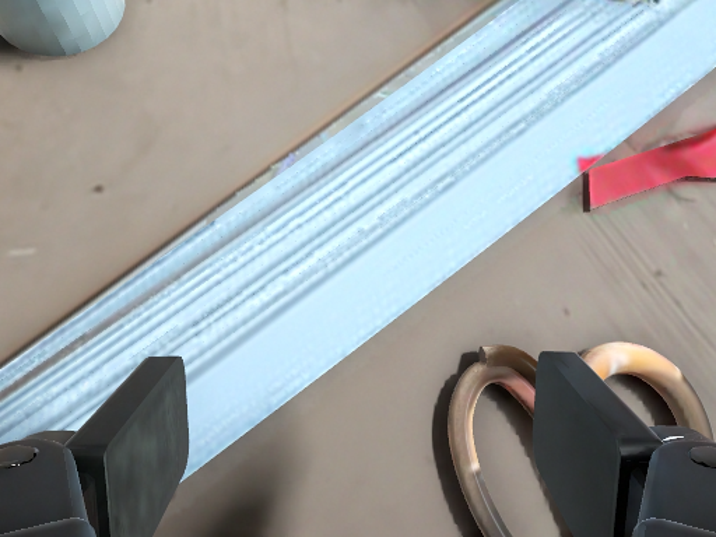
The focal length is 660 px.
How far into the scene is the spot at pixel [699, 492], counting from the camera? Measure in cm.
Maybe 6.7 cm.
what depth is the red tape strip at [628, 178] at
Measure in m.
That's 0.207 m.
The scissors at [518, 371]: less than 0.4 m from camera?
yes
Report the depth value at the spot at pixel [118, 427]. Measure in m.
I'd say 0.087 m.
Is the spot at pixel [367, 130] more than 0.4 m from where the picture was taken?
no
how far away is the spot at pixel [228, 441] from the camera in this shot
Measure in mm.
Roughly 174 mm from the viewpoint.
